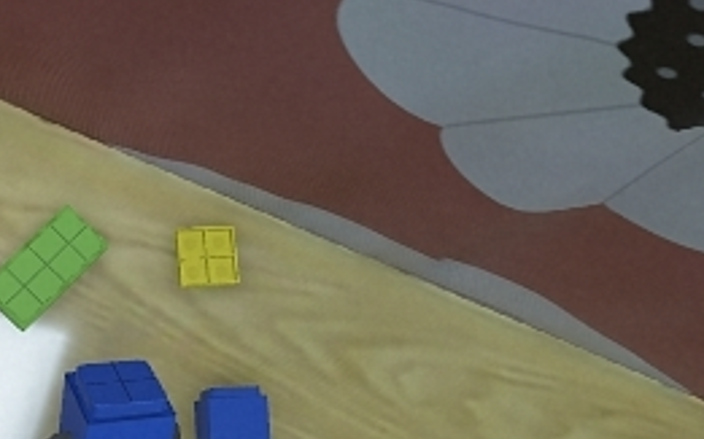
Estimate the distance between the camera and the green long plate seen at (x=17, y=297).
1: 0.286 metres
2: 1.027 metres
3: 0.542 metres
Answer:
3
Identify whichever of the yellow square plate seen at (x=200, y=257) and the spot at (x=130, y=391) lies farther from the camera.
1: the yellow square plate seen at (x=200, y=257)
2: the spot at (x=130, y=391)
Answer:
1
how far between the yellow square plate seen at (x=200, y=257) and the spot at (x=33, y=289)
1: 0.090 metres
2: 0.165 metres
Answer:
1
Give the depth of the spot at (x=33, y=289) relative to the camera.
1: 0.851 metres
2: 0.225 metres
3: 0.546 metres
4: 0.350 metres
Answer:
3
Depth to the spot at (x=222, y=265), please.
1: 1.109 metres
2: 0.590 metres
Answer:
2
